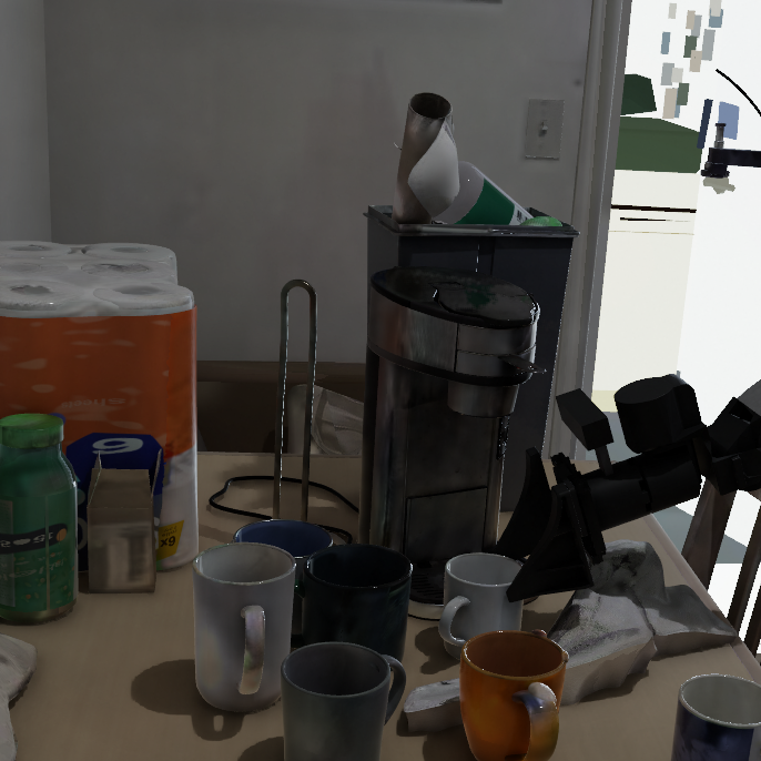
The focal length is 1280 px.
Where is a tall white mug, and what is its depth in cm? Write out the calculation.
Position in the image: (247, 625)
Endpoints: (244, 542), (244, 711)
Apparent size = 711 - 542 = 169 px
Real size ~ 14.8 cm
Distance from the camera = focal length * real size / apparent size = 1280 * 14.8 / 169 = 112.1 cm
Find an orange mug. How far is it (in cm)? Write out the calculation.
Position in the image: (508, 697)
Endpoints: (460, 699), (561, 699)
Apparent size = 561 - 460 = 101 px
Real size ~ 8.1 cm
Distance from the camera = focal length * real size / apparent size = 1280 * 8.1 / 101 = 102.7 cm
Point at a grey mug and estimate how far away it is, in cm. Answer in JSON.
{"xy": [349, 712], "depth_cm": 97.6}
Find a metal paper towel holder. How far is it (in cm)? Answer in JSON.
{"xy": [307, 406], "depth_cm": 137.1}
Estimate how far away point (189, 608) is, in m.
1.291
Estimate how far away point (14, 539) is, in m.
1.211
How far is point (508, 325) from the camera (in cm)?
121.3
